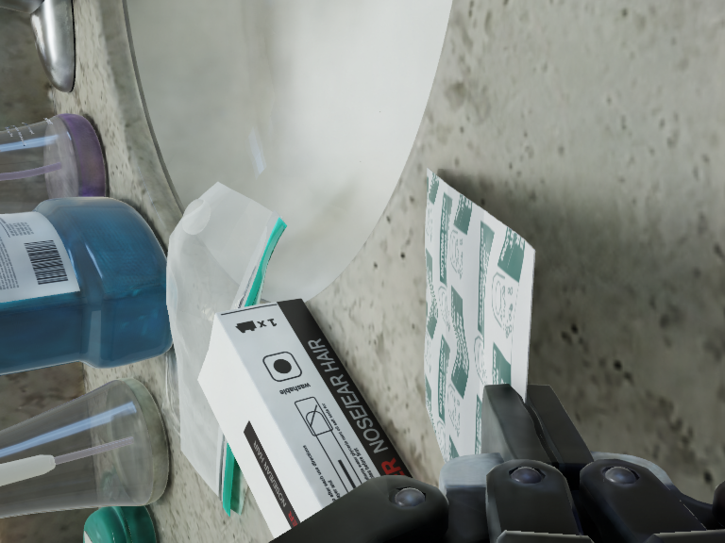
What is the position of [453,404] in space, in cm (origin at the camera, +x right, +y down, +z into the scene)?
(2.5, 3.7, 22.6)

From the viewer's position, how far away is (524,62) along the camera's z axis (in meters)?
0.243

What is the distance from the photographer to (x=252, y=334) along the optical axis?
0.336m

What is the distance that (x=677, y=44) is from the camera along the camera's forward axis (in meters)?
0.203

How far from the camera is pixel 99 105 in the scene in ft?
1.765

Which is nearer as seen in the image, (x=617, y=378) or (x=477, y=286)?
(x=477, y=286)

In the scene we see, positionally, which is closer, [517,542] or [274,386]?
[517,542]

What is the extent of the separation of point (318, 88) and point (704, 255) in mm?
395

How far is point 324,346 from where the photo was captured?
34.5 cm

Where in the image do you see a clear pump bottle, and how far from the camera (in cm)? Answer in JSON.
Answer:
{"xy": [42, 462], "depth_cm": 48.2}

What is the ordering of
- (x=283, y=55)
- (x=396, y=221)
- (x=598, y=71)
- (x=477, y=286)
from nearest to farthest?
1. (x=477, y=286)
2. (x=598, y=71)
3. (x=396, y=221)
4. (x=283, y=55)

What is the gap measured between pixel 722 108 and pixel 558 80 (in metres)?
0.051

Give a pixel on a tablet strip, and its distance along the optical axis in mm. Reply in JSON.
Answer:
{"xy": [499, 285], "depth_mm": 170}

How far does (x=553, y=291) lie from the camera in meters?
0.245

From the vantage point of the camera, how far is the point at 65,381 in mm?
635

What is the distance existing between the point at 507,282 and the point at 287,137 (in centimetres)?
42.2

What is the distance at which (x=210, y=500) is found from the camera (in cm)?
47.5

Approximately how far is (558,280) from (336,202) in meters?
0.284

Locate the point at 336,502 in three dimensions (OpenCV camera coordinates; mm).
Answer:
(-4, 33, 116)
